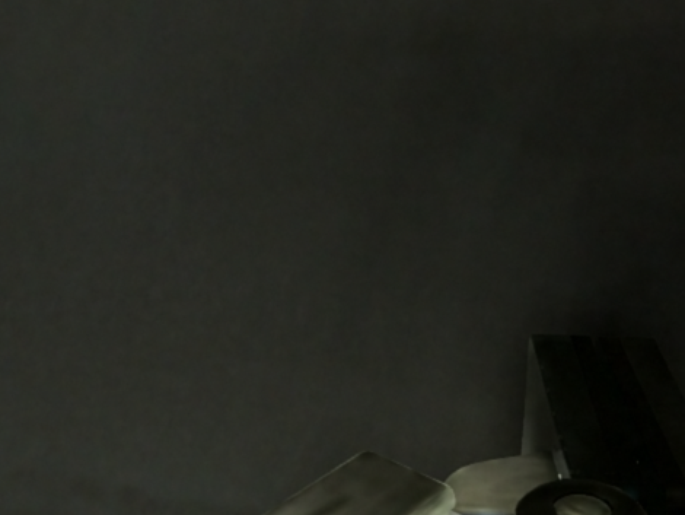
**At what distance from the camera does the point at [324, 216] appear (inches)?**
8.1 inches.

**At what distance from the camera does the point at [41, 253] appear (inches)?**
8.4 inches.

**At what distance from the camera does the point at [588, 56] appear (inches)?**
8.2 inches.

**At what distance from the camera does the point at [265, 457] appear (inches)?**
7.4 inches.

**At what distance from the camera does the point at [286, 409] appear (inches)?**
7.5 inches.

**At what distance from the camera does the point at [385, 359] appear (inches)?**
7.5 inches.

